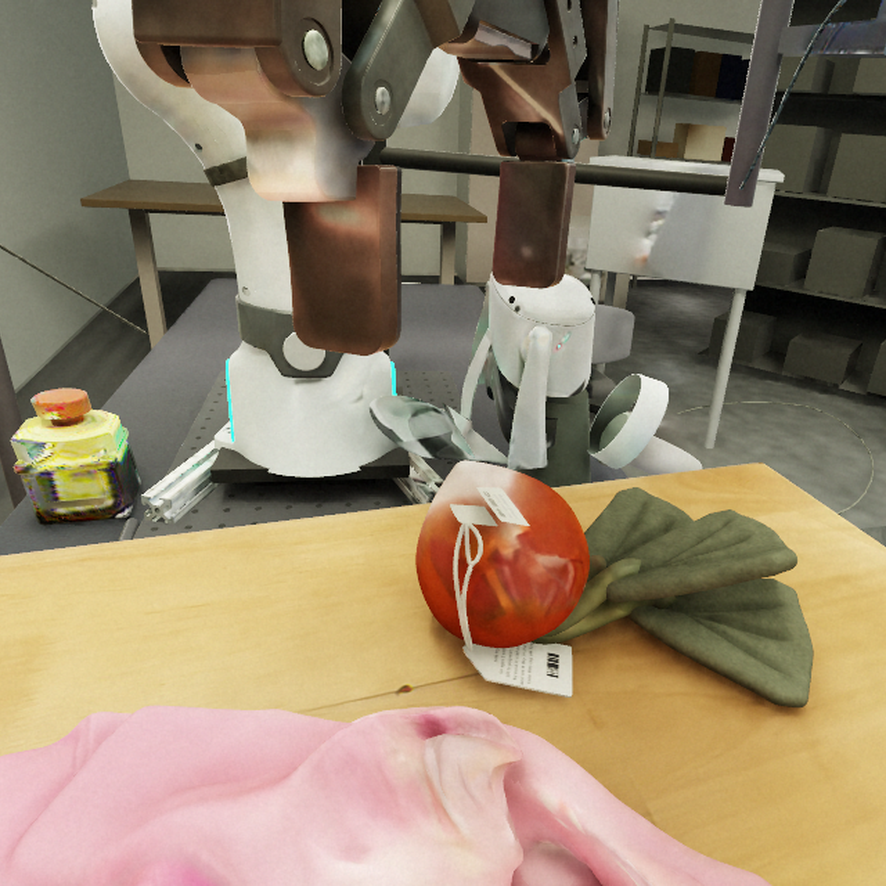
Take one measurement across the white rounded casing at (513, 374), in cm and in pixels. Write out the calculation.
True size ~ 18.6 cm
Edge pixels: (436, 458), (589, 292)
Size in the image = sqrt((589 - 436)**2 + (458 - 292)**2) = 226 px
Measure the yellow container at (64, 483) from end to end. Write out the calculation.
True size ~ 11.6 cm
Edge pixels: (69, 389), (81, 521)
Size in the image = sqrt((81 - 69)**2 + (521 - 389)**2) = 133 px
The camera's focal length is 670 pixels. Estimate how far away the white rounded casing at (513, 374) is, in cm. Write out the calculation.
Distance from the camera = focal length * true size / size in the image = 670 * 18.6 / 226 = 55.1 cm
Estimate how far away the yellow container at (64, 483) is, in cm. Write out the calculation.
Distance from the camera = focal length * true size / size in the image = 670 * 11.6 / 133 = 58.4 cm
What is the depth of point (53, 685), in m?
0.26
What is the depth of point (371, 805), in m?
0.17
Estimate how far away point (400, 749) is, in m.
0.17
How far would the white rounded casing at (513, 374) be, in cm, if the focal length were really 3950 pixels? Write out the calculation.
Distance from the camera = focal length * true size / size in the image = 3950 * 18.6 / 226 = 325.1 cm
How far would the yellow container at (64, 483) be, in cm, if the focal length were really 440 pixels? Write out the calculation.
Distance from the camera = focal length * true size / size in the image = 440 * 11.6 / 133 = 38.4 cm
